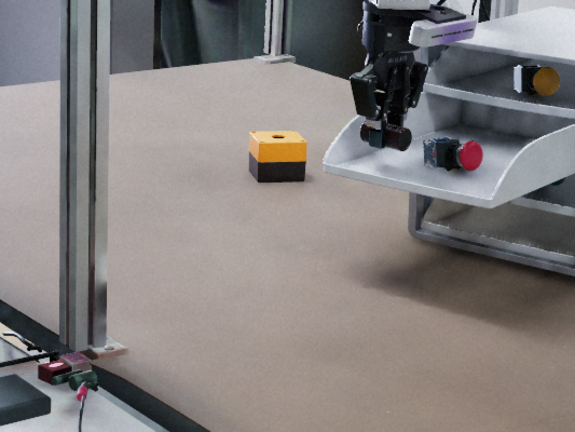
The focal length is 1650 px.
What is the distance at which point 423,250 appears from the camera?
7.498 ft

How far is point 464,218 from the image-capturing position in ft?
7.78

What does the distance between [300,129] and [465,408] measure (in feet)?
3.96

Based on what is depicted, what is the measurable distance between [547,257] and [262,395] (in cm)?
58.5

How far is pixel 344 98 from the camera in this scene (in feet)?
10.33

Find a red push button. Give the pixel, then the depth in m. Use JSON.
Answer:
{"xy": [445, 157], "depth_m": 2.109}

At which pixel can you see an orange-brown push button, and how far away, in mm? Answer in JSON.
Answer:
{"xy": [530, 76], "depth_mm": 2224}

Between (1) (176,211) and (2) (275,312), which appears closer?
(2) (275,312)

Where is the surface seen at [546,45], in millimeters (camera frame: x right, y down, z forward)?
(345, -226, 2192)

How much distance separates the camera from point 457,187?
2048mm

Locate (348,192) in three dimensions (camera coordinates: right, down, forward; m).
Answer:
(0.095, -0.036, 2.539)

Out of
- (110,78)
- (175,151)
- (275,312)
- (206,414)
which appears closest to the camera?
(206,414)

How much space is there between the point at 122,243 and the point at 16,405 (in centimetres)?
56.9

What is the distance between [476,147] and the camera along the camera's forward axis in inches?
82.11

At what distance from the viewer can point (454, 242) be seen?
2.29 meters

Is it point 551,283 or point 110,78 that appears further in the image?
point 110,78

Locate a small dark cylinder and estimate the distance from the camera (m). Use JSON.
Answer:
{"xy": [402, 143], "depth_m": 2.089}

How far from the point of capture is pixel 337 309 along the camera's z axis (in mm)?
2044

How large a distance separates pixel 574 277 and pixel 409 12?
1.475ft

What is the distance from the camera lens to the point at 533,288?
7.056 ft
